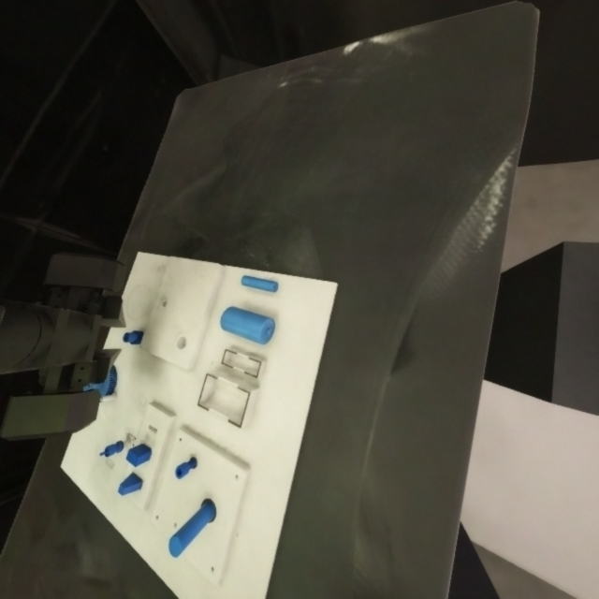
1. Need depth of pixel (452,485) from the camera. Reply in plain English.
Maybe 16.4 cm.
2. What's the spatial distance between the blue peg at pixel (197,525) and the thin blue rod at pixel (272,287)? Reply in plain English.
About 25.3 cm apart.
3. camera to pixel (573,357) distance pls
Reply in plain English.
It's 15.6 cm away.
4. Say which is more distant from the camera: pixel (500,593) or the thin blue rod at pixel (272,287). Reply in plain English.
Pixel (500,593) is deeper.
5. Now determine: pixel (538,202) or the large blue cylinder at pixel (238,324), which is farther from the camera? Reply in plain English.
That would be pixel (538,202).
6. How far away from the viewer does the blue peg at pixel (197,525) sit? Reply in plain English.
Its depth is about 19.2 cm.
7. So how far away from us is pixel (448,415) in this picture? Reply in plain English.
Depth: 17.4 cm.
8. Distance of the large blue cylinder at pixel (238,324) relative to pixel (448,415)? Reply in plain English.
22.3 cm
